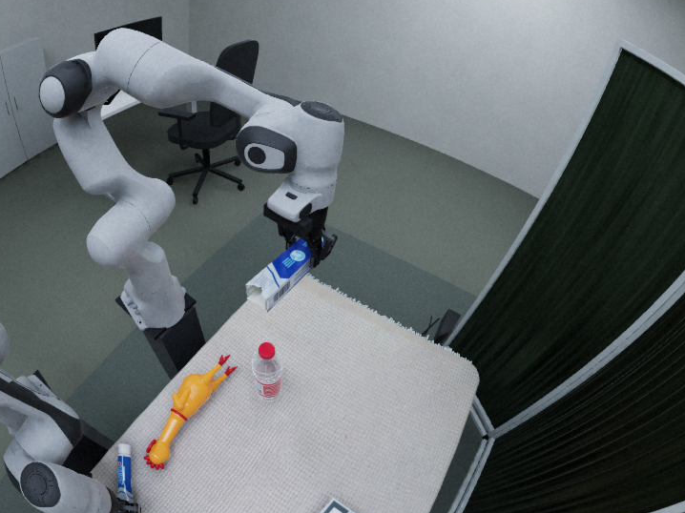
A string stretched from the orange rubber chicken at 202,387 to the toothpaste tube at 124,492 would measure 32.4cm.
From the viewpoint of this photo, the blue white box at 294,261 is 71.0cm away.
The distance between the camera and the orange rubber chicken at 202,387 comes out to 72.0cm.
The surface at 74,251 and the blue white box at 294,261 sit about 203.4cm from each other.
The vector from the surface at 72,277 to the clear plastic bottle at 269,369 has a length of 184.7cm.
